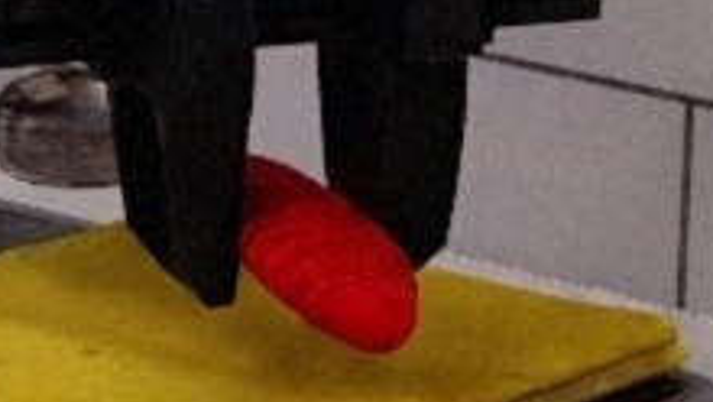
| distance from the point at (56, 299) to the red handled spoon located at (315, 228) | 0.07 meters |
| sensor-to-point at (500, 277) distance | 0.95 meters |
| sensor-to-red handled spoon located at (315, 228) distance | 0.83 meters |
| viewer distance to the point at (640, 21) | 0.93 meters |
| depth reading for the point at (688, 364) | 0.90 meters |
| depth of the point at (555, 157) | 0.94 meters |
